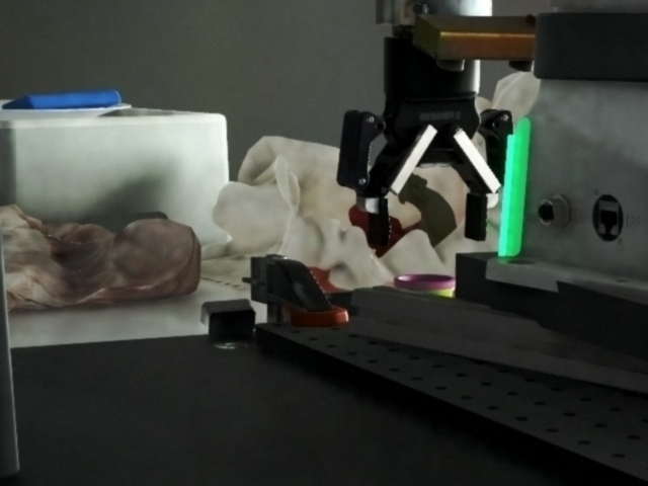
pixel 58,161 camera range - 1.69 m
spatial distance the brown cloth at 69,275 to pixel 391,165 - 0.40 m
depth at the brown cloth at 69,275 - 1.61 m
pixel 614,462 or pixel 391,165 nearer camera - pixel 614,462
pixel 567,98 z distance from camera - 0.92 m
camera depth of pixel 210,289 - 1.68 m
